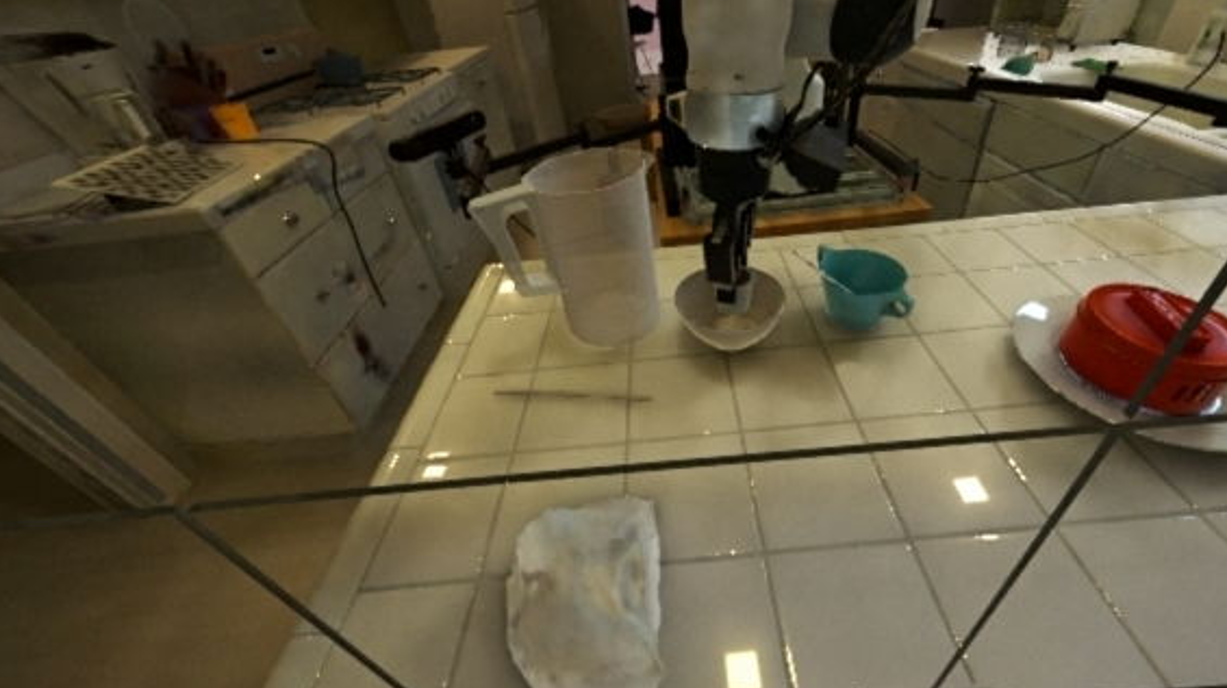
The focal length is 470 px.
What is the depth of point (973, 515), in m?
0.374
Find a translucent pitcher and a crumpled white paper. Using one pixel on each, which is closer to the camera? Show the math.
Translucent pitcher: pixel (572, 237), depth ≈ 48.0 cm
Crumpled white paper: pixel (574, 667), depth ≈ 27.5 cm
Compare the depths: 27.5 < 48.0
Answer: crumpled white paper
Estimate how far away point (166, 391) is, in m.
1.415
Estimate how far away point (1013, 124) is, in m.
1.404
